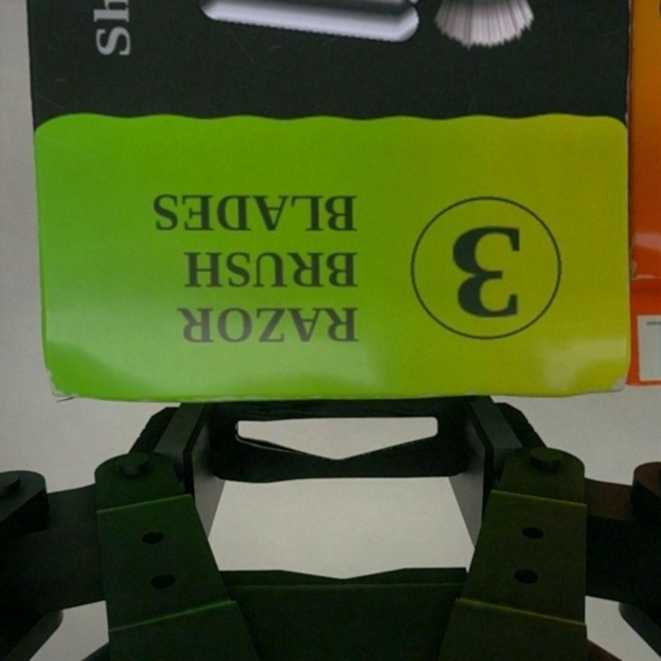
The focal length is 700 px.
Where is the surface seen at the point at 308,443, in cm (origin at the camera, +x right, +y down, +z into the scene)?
(-1.7, 8.8, 54.9)

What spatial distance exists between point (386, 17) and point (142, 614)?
94mm

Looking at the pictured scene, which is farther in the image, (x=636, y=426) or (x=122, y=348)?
(x=636, y=426)

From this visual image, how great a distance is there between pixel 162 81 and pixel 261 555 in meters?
0.496

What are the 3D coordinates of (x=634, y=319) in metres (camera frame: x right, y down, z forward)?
(0.073, -0.003, 0.168)

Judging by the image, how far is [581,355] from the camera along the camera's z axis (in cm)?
11.6

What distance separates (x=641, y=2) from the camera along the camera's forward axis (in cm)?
15.4

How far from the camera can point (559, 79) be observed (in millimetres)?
115

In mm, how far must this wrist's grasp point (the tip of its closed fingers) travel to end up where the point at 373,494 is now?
412

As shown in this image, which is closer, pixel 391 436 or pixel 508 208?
pixel 508 208

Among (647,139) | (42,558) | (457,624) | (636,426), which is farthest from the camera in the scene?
(636,426)

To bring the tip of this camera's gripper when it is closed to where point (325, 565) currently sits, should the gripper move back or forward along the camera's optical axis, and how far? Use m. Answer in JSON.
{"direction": "forward", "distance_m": 0.403}

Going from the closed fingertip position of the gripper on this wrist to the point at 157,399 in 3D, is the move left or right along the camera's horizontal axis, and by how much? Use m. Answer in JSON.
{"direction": "left", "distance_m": 0.030}

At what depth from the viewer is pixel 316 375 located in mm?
116

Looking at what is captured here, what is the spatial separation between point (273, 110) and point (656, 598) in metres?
0.096

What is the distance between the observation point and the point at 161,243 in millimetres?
116

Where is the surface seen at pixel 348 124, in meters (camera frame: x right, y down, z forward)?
(0.003, -0.034, 0.115)

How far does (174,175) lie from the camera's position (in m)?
0.115

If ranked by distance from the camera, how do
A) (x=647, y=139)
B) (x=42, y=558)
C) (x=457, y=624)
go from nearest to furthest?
(x=457, y=624) < (x=42, y=558) < (x=647, y=139)

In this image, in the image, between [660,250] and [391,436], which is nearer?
[660,250]

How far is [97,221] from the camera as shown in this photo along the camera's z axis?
11.5 centimetres

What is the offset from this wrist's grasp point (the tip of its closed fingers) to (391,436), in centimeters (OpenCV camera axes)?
(4.6, 6.0, 39.2)

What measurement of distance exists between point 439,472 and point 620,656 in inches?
20.37

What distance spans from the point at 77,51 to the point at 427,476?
9.8 cm

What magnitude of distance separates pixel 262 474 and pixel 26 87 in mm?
499

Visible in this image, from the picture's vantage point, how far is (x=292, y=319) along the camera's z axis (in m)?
0.116

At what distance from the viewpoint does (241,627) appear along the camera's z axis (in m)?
0.064
